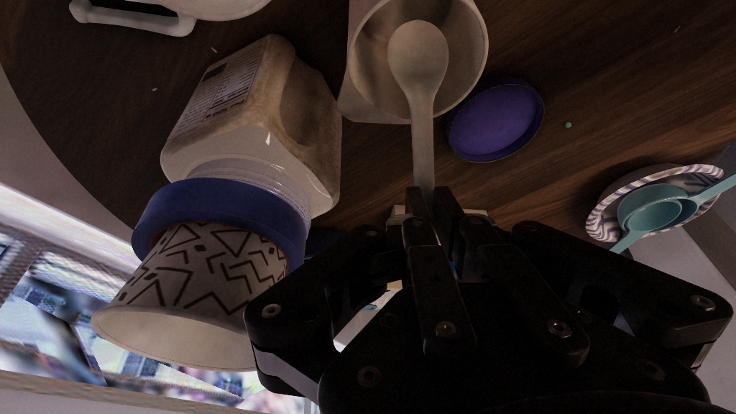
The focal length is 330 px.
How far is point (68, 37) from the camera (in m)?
0.265
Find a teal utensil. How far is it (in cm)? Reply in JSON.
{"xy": [637, 228], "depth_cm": 44.1}
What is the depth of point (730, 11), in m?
0.268
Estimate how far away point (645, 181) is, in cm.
36.8
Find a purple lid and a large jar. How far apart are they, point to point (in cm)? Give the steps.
Purple lid: at (492, 115), depth ≈ 33.3 cm
Large jar: at (266, 139), depth ≈ 19.7 cm
Difference in the image plane ≈ 19.6 cm
Depth difference = 33.3 - 19.7 = 13.6 cm
Straight-line distance = sqrt(difference in the image plane^2 + depth difference^2) = sqrt(19.6^2 + 13.6^2) = 23.9 cm
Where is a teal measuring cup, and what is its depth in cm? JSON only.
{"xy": [661, 193], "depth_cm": 39.5}
